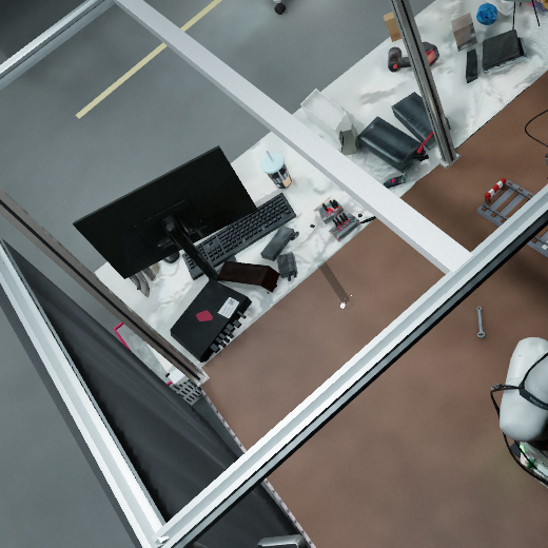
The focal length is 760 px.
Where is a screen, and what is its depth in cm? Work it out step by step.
Pixel: (143, 213)
Edges: (113, 268), (250, 196)
Apparent size = sqrt((250 - 113)**2 + (268 - 196)**2) = 155 px
Actual size ~ 54.5 cm
Depth = focal length * actual size / apparent size = 760 * 54.5 / 155 = 267.2 cm
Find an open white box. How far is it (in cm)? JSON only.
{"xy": [315, 118], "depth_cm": 299.4}
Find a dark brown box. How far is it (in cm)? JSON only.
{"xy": [265, 278], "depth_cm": 257.5}
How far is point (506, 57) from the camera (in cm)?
285.9
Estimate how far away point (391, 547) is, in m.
2.051
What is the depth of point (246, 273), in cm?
262.9
